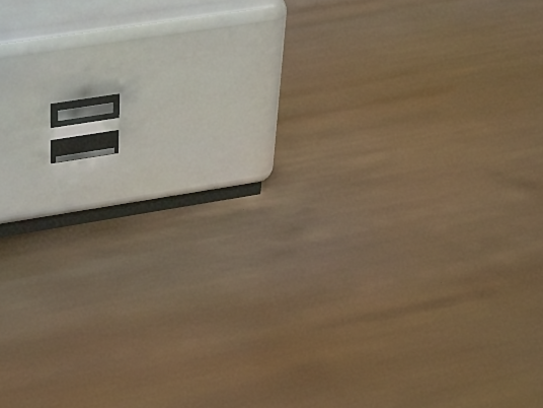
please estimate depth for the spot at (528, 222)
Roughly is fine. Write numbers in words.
forty centimetres
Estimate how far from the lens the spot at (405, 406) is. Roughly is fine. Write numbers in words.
thirty-six centimetres
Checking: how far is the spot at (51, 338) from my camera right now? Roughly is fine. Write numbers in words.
thirty-seven centimetres
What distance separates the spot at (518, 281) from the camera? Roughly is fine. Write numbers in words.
thirty-nine centimetres
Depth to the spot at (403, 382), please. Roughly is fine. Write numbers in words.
thirty-six centimetres
